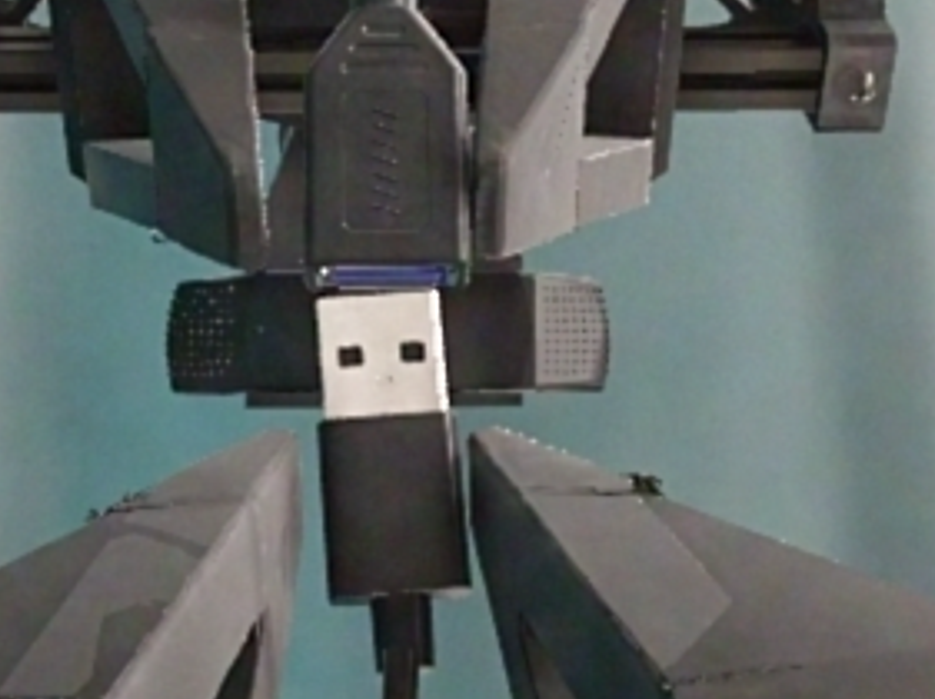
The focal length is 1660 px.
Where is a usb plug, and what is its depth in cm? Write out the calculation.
Pixel: (397, 527)
Opposite edges: (378, 296), (403, 645)
Apparent size = sqrt((403 - 378)^2 + (645 - 296)^2) = 350 px
Physical size: about 3.5 cm
Distance from the camera = focal length * physical size / apparent size = 1660 * 3.5 / 350 = 16.6 cm
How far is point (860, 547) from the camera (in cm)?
67.3
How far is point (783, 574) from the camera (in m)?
0.112
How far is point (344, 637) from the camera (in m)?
0.632
